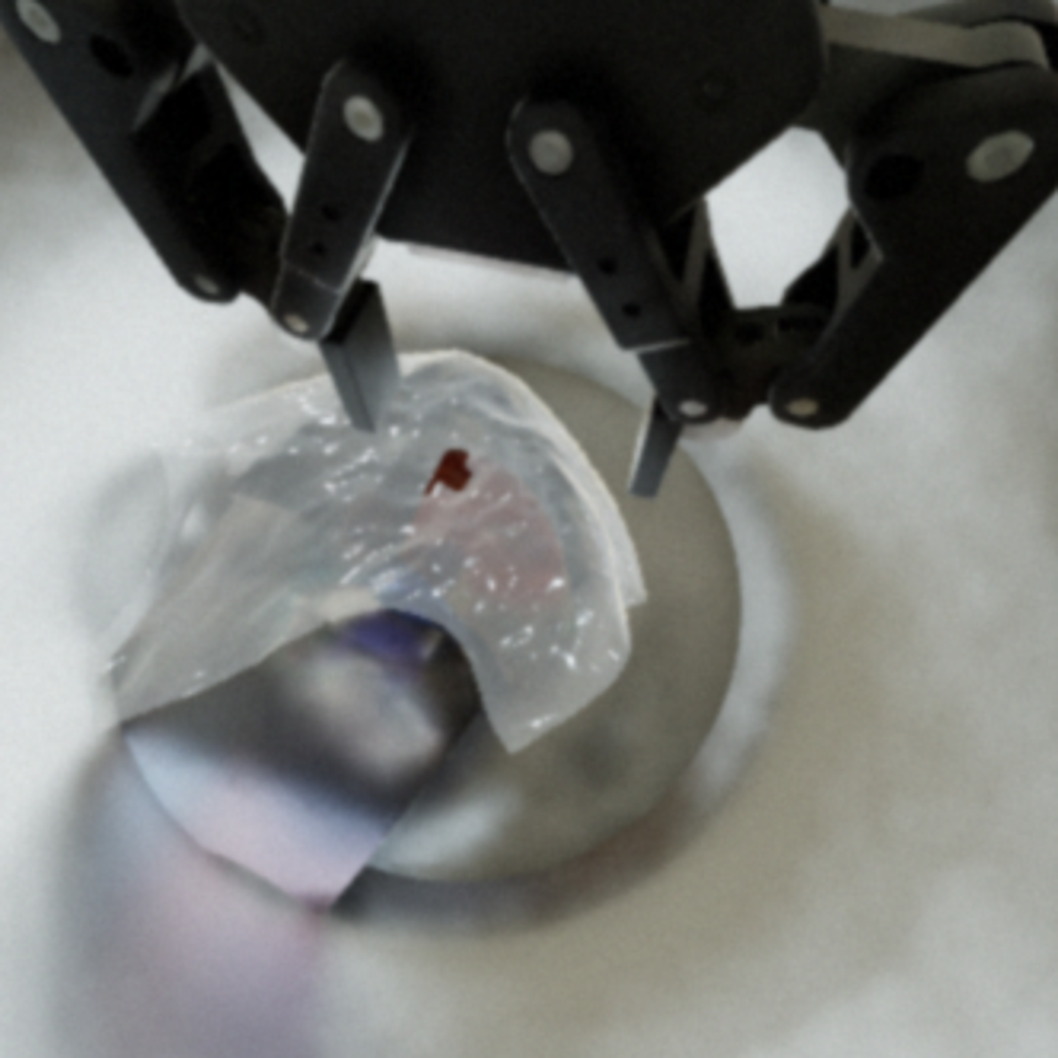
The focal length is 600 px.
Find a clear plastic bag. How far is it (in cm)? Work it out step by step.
Pixel: (240, 648)
Endpoints: (134, 761), (560, 424)
Apparent size = √((560 − 134)² + (761 − 424)²) = 543 px
Real size ≈ 15.3 cm
Distance from the camera = focal length × real size / apparent size = 600 × 15.3 / 543 = 16.9 cm
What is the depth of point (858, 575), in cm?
15.0
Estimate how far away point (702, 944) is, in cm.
9.2
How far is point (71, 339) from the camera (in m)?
0.156
